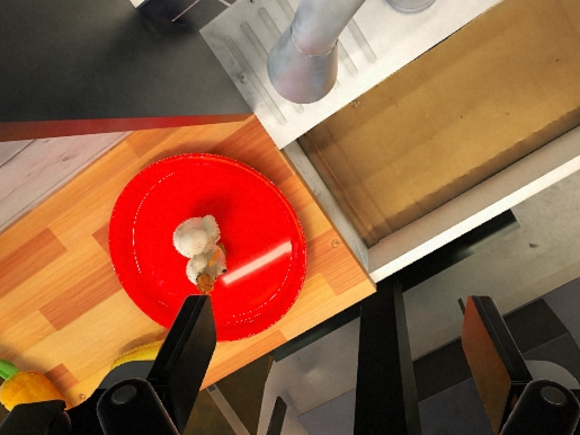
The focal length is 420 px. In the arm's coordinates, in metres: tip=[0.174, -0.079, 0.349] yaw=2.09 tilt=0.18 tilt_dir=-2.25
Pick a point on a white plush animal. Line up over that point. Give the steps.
White plush animal: pixel (202, 242)
Where the gripper would land: (358, 157)
Gap right in the picture ≈ -0.121 m
Gap up in the picture ≈ -0.047 m
Picture right, in the arm's axes = (cos(yaw), sin(yaw)) = (cos(2.09), sin(2.09)) = (-0.496, 0.868)
Picture up, in the arm's axes = (-sin(yaw), cos(yaw)) = (-0.868, -0.496)
Move = gap right × picture right + gap up × picture up = -0.121 × (-0.496, 0.868) + (-0.047) × (-0.868, -0.496) = (0.101, -0.082) m
Target = tip + move = (0.174, -0.079) + (0.101, -0.082) = (0.275, -0.161) m
Distance to move = √(0.101² + (-0.082)²) = 0.130 m
Already lined up (within 0.02 m)? 0.130 ≥ 0.02, so no
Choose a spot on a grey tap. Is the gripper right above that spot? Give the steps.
Grey tap: pixel (320, 25)
Where the gripper would land: (358, 157)
Gap right in the picture ≈ -0.009 m
Gap up in the picture ≈ 0.094 m
Picture right, in the arm's axes = (cos(yaw), sin(yaw)) = (cos(2.09), sin(2.09)) = (-0.496, 0.868)
Picture up, in the arm's axes = (-sin(yaw), cos(yaw)) = (-0.868, -0.496)
Move = gap right × picture right + gap up × picture up = -0.009 × (-0.496, 0.868) + 0.094 × (-0.868, -0.496) = (-0.077, -0.054) m
Target = tip + move = (0.174, -0.079) + (-0.077, -0.054) = (0.097, -0.133) m
Distance to move = √((-0.077)² + (-0.054)²) = 0.094 m
Lined up (within 0.02 m)? 0.094 ≥ 0.02, so no
